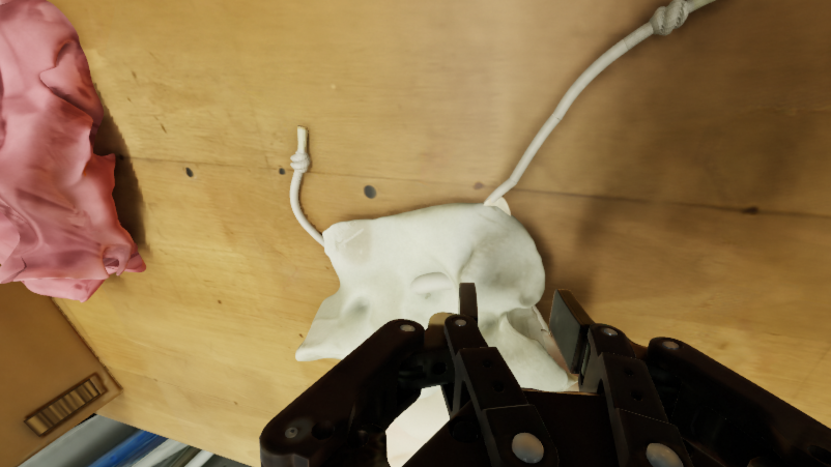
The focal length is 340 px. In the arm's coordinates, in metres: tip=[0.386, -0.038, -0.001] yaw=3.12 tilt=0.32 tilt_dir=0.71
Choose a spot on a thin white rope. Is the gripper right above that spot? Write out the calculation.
Thin white rope: at (662, 18)
Where the gripper would land: (523, 262)
Error right in the image ≈ 0.038 m
Error up in the image ≈ 0.123 m
Image right, in the arm's axes = (cos(yaw), sin(yaw)) = (cos(3.12), sin(3.12)) = (-1.000, 0.022)
Image up, in the arm's axes = (-sin(yaw), cos(yaw)) = (-0.022, -1.000)
Move = error right · image right + error up · image up = 0.038 · (-1.000, 0.022) + 0.123 · (-0.022, -1.000) = (-0.041, -0.122) m
New position = tip + move = (0.386, -0.038) + (-0.041, -0.122) = (0.345, -0.160) m
Distance to move = √((-0.041)² + (-0.122)²) = 0.129 m
Lined up (within 0.02 m)? 0.129 ≥ 0.02, so no
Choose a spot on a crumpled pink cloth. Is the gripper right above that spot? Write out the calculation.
Crumpled pink cloth: at (44, 173)
Where the gripper would land: (523, 262)
Error right in the image ≈ -0.333 m
Error up in the image ≈ 0.018 m
Image right, in the arm's axes = (cos(yaw), sin(yaw)) = (cos(3.12), sin(3.12)) = (-1.000, 0.022)
Image up, in the arm's axes = (-sin(yaw), cos(yaw)) = (-0.022, -1.000)
Move = error right · image right + error up · image up = -0.333 · (-1.000, 0.022) + 0.018 · (-0.022, -1.000) = (0.333, -0.025) m
New position = tip + move = (0.386, -0.038) + (0.333, -0.025) = (0.719, -0.063) m
Distance to move = √(0.333² + (-0.025)²) = 0.334 m
Lined up (within 0.02 m)? 0.334 ≥ 0.02, so no
